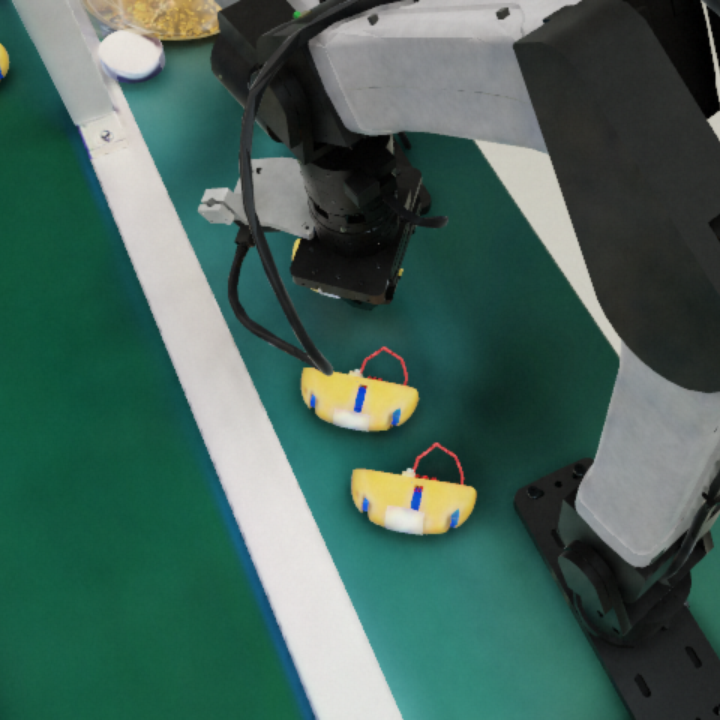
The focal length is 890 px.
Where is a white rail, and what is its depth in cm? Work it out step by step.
Position in the image: (216, 402)
Endpoints: (187, 401), (248, 374)
Size in pixels = √((248 − 187)² + (401 − 374)²) = 67 px
Physical size ≈ 5.0 cm
Depth = focal length × physical size / size in pixels = 890 × 5.0 / 67 = 66.4 cm
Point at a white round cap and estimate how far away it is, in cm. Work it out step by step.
Position in the image: (137, 62)
Endpoints: (99, 57), (164, 57)
Size in pixels = 164 − 99 = 65 px
Physical size ≈ 5.8 cm
Depth = focal length × physical size / size in pixels = 890 × 5.8 / 65 = 79.4 cm
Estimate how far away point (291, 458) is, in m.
0.66
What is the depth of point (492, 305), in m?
0.73
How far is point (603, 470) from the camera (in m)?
0.45
